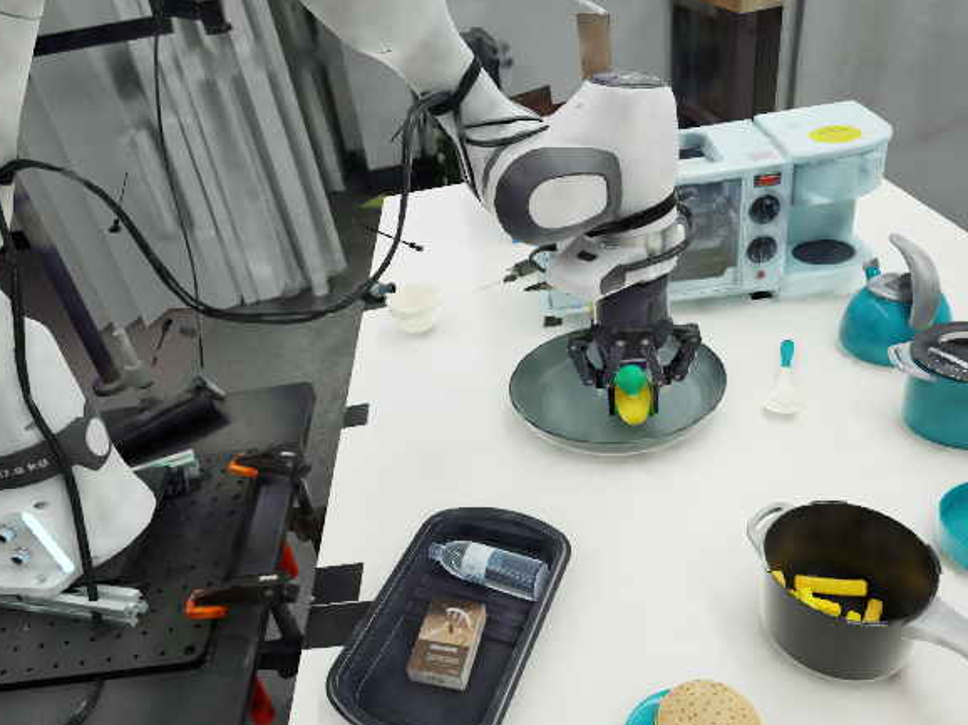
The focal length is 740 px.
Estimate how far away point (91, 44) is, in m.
0.913
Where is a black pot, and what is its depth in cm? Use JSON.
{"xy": [903, 558], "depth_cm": 57.1}
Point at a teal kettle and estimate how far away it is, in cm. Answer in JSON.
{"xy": [885, 322], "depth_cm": 83.6}
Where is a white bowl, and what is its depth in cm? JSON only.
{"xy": [416, 298], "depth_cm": 115.6}
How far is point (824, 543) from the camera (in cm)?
61.5
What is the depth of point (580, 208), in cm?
63.4
